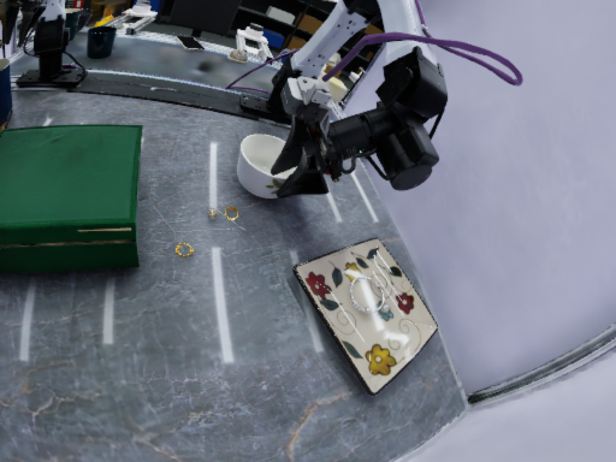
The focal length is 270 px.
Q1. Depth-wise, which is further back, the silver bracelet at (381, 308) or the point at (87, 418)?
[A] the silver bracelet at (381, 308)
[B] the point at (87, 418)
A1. A

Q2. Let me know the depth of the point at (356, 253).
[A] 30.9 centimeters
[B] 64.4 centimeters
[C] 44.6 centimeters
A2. C

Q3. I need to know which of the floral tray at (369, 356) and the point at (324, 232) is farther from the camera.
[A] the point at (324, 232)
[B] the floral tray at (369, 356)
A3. A

